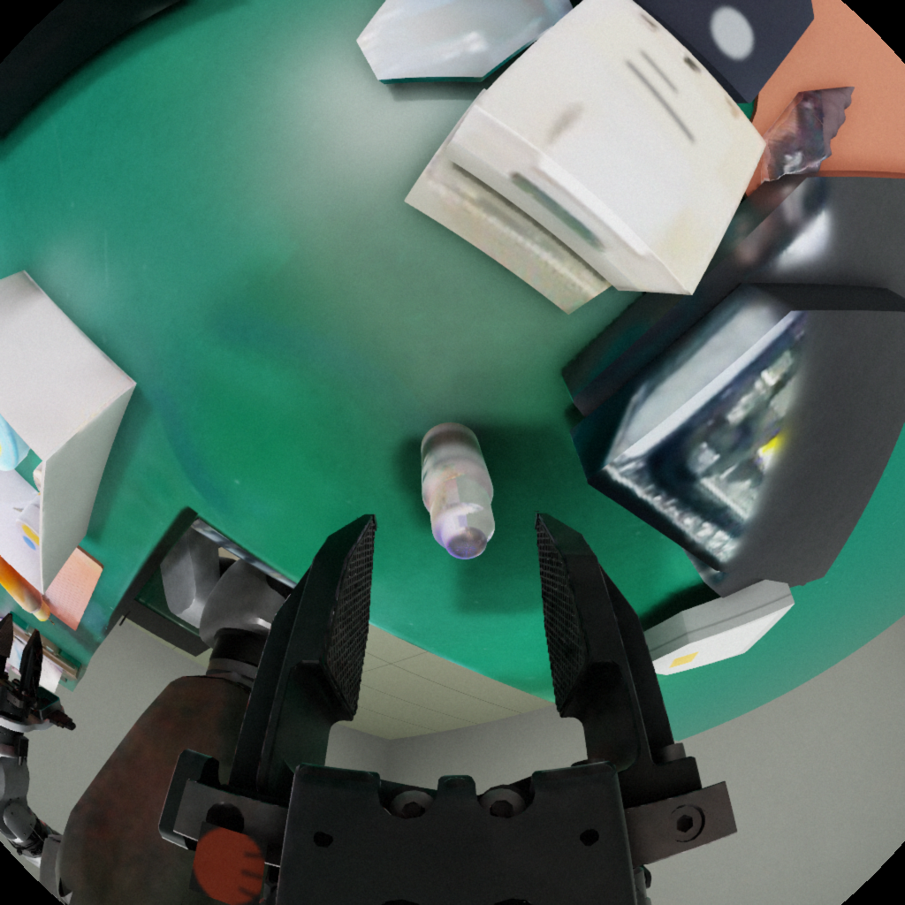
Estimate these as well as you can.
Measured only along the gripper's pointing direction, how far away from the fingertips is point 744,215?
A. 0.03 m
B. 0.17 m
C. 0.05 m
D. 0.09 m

A

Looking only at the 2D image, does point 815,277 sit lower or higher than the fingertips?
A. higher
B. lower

A

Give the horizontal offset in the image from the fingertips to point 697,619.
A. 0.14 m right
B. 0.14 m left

A

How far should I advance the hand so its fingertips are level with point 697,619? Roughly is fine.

0.03 m

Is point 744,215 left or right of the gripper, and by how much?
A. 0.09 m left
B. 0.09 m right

B

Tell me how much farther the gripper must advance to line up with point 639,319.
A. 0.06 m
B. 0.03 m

B

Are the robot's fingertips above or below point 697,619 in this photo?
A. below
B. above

B

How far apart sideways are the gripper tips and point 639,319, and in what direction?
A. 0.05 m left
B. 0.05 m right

B

